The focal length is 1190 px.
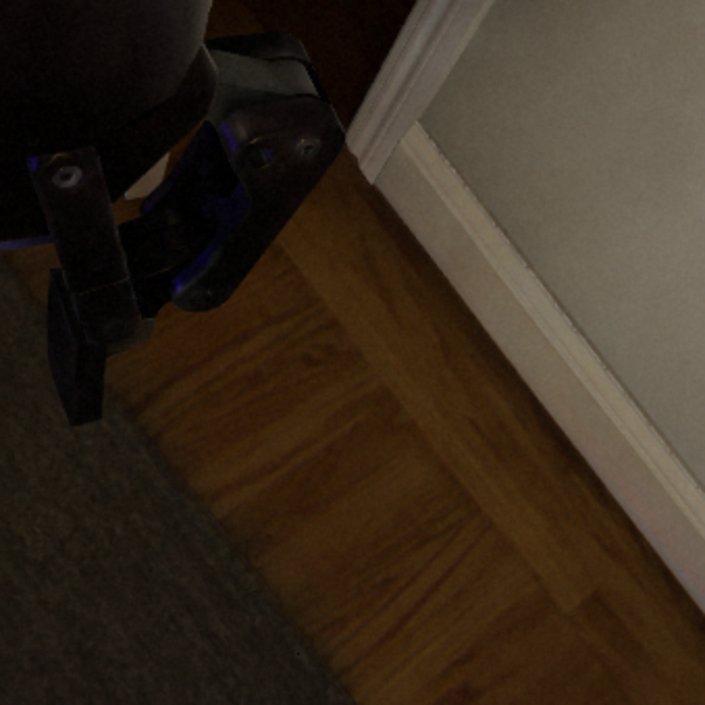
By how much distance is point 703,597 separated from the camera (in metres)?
1.295

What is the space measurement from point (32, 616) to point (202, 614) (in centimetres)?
15.3

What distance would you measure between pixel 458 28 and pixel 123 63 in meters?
0.986

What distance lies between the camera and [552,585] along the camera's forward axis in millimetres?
1271

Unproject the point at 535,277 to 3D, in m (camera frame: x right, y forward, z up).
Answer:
(0.191, 1.237, 0.078)

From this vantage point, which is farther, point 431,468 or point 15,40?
point 431,468

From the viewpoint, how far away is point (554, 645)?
124.7 cm

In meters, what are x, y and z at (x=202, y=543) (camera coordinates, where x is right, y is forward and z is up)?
(-0.144, 1.180, -0.186)

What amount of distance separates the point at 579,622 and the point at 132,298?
1.091m

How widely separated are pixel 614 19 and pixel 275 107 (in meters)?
0.808

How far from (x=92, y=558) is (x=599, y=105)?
0.626 meters

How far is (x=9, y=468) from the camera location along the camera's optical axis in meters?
1.156

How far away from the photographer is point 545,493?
4.287 ft

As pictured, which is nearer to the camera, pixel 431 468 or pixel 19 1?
pixel 19 1

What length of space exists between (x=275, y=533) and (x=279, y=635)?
10.2 centimetres

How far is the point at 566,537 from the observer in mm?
1295

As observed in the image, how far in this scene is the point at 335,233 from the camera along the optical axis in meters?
1.347

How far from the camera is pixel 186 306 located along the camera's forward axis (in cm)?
26.7

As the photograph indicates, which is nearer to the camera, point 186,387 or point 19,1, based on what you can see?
point 19,1

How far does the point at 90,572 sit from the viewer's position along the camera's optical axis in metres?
1.142

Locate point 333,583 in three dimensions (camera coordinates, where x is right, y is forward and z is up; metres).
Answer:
(-0.018, 1.207, -0.233)
